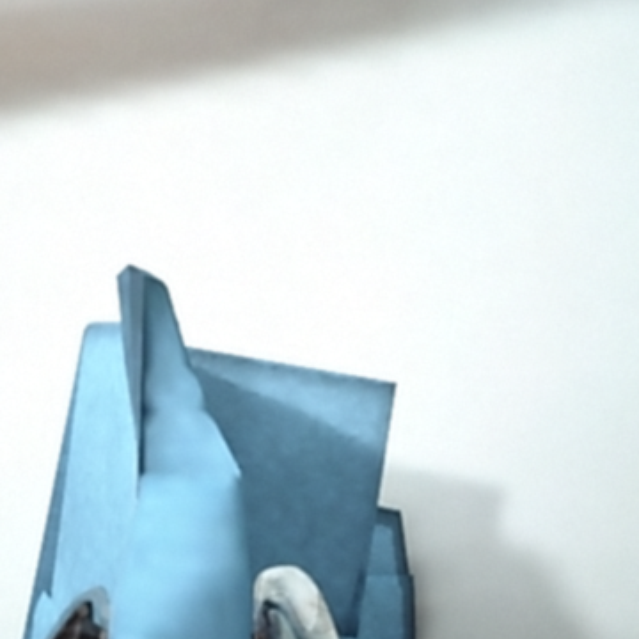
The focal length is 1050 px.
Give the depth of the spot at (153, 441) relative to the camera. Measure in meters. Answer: Approx. 0.109 m.
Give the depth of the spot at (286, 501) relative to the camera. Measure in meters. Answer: Approx. 0.286 m.
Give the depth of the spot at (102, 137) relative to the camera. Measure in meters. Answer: Approx. 0.608 m.
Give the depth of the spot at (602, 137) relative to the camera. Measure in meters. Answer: Approx. 0.627 m.
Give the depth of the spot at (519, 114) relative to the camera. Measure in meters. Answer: Approx. 0.635 m.
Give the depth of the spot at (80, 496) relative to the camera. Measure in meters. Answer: Approx. 0.246 m.
